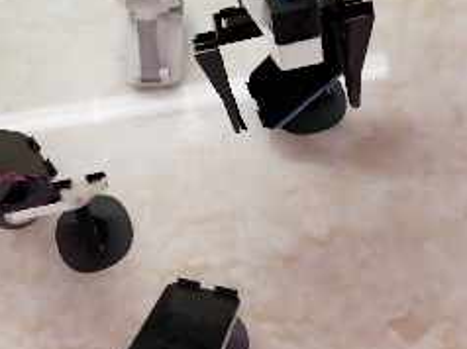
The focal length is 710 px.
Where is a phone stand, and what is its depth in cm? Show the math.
Pixel: (83, 251)
Opposite edges: (61, 253), (129, 217)
Span in pixels = sqrt((129 - 61)^2 + (253 - 217)^2) = 77 px
True span: about 8.2 cm
Depth = focal length * true span / span in pixels = 710 * 8.2 / 77 = 75.6 cm
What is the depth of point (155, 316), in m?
0.618
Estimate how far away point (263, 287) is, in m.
0.701
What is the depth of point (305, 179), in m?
0.742
